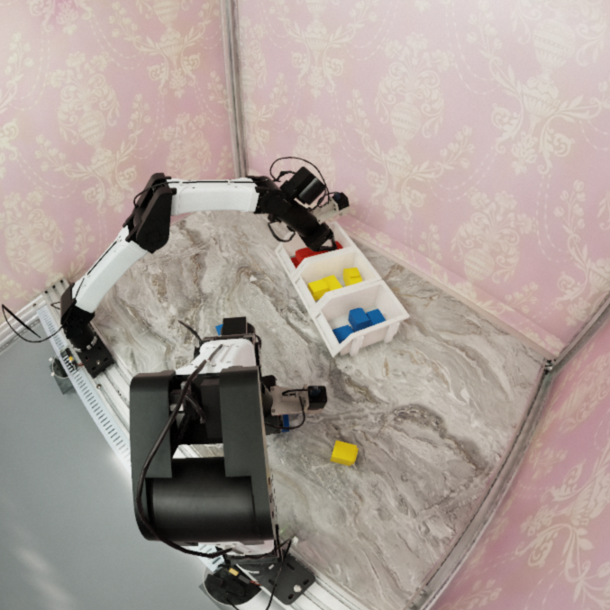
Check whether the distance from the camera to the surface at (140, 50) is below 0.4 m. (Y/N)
N
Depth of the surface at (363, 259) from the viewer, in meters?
approximately 0.849 m
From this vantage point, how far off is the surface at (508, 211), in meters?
approximately 0.680 m
